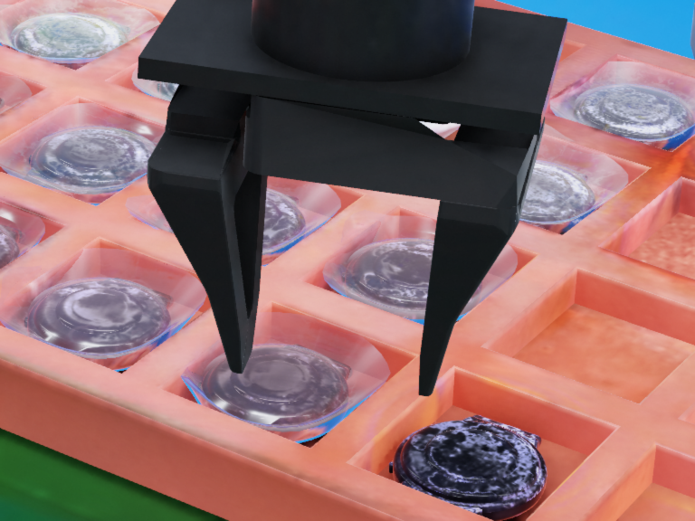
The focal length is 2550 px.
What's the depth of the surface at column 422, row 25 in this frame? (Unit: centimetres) 63.4
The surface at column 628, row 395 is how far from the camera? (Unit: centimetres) 84.1
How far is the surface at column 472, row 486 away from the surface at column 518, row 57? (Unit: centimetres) 16.7
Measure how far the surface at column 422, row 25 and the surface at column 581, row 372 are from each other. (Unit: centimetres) 24.5
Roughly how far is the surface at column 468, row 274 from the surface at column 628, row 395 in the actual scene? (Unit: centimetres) 19.6
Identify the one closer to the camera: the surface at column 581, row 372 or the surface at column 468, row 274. surface at column 468, row 274
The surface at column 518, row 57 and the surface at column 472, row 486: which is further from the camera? surface at column 472, row 486
